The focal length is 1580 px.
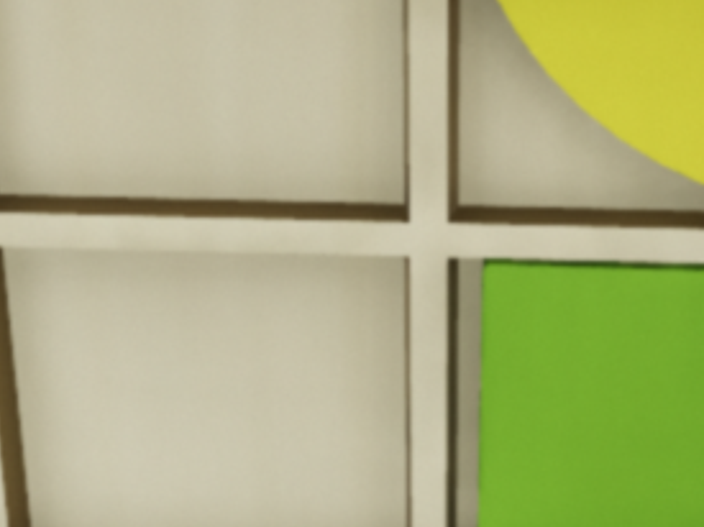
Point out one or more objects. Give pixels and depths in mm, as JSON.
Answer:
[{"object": "green square tile", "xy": [702, 392], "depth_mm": 98}]

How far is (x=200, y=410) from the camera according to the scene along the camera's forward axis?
0.106m

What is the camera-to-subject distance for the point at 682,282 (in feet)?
0.313

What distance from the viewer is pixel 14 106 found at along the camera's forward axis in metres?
0.099

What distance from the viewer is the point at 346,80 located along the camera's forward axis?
0.316ft

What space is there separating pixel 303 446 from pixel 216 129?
2.2cm

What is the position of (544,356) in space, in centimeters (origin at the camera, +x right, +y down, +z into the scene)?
(1.2, 0.6, 9.8)

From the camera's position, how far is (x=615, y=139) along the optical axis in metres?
0.096

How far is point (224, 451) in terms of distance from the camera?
10.7cm

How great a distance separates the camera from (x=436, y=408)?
0.101 m

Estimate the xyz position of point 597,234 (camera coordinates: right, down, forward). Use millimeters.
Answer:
(15, -2, 95)

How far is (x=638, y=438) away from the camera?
0.100m
